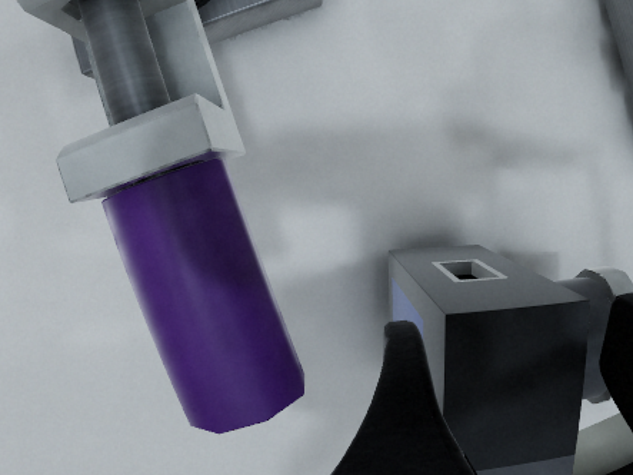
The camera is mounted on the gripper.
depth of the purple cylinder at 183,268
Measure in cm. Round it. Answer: Around 6 centimeters
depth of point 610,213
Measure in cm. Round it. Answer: Around 20 centimeters
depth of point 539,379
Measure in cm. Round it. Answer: Around 12 centimeters
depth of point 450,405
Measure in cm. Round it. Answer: Around 12 centimeters
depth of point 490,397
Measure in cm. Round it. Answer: Around 12 centimeters
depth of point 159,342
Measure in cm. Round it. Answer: Around 7 centimeters
